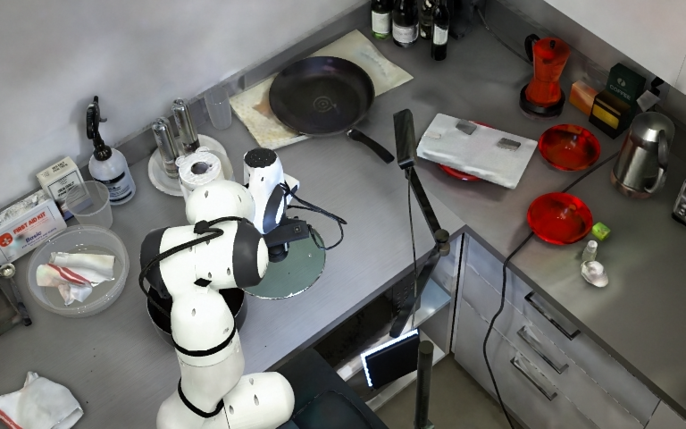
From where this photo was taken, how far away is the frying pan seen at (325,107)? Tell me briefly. That's 2.70 meters.
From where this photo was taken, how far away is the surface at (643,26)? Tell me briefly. That's 2.00 meters.
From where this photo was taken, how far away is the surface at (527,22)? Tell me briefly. That's 2.75 meters.
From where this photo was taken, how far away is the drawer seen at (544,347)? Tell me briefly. That's 2.52 meters.
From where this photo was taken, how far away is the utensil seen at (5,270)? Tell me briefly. That's 2.40 meters.
